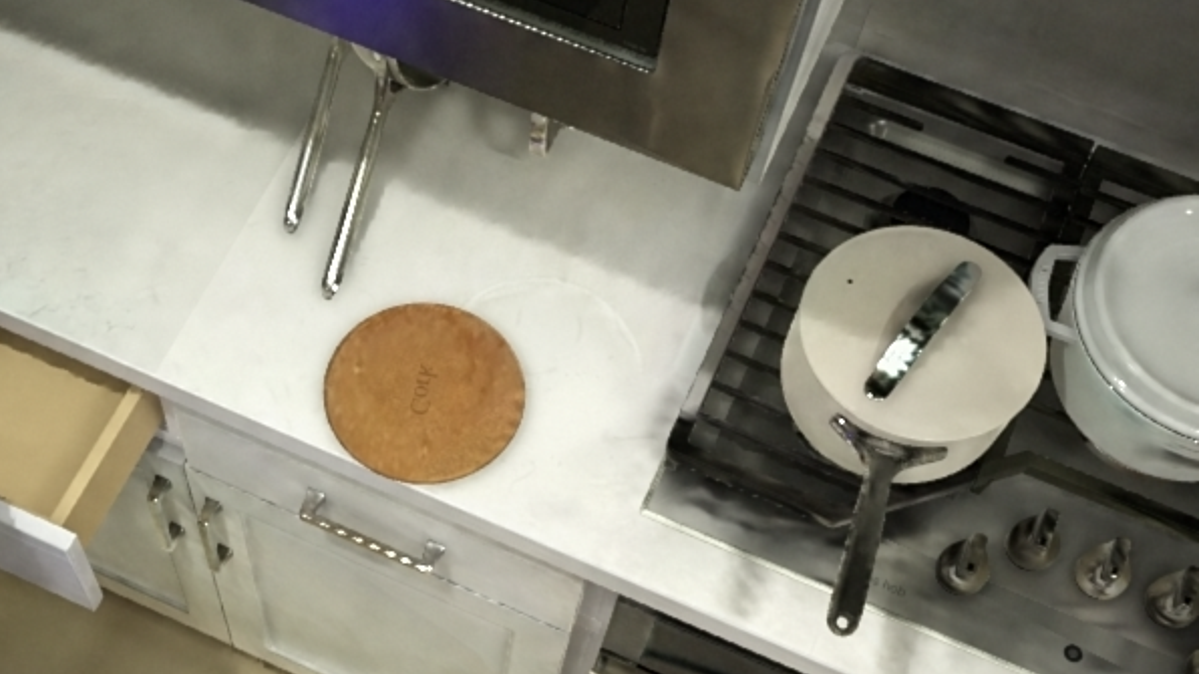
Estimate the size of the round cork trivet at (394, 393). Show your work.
Real size ≈ 18.3 cm
Opposite edges: (324, 393), (525, 393)
Size in pixels = 525 - 324 = 201 px
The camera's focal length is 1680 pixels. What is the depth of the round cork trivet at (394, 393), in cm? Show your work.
Depth = focal length · real size / size in pixels = 1680 · 18.3 / 201 = 153.0 cm
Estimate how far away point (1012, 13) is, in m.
1.590
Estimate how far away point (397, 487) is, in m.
1.523
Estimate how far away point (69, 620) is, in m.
2.444
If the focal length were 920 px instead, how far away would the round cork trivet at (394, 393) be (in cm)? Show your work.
Depth = focal length · real size / size in pixels = 920 · 18.3 / 201 = 83.8 cm
